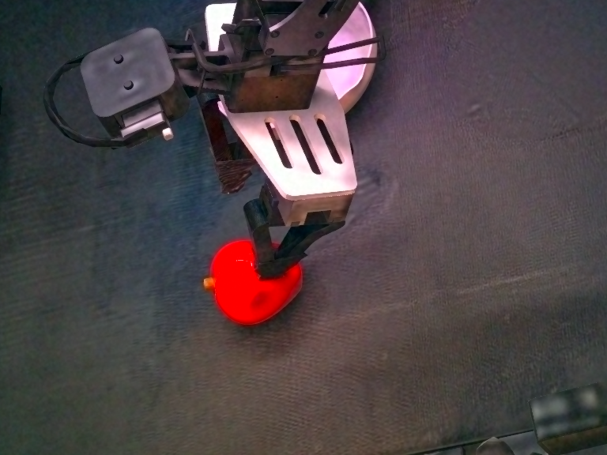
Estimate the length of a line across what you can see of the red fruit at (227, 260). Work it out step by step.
Physical span ≈ 3.9 cm
Endpoints: (204, 288), (245, 240)
Span in pixels = √((245 - 204)² + (288 - 240)²) = 63 px
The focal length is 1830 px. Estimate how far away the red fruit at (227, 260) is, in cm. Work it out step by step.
Depth = focal length · physical span / span in pixels = 1830 · 3.9 / 63 = 113.3 cm
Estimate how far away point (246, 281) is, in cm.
110.0
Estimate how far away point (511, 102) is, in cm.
115.2
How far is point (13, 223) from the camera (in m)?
1.262
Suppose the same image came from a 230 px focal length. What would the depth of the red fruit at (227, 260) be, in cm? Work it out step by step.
Depth = focal length · physical span / span in pixels = 230 · 3.9 / 63 = 14.2 cm
